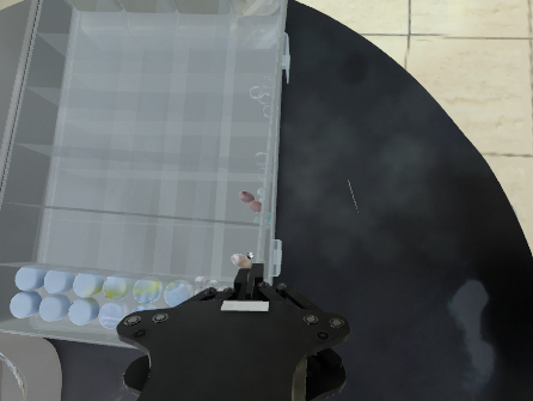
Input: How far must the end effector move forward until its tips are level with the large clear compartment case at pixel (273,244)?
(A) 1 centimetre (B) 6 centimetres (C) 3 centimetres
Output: B
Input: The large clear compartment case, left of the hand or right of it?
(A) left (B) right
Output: B
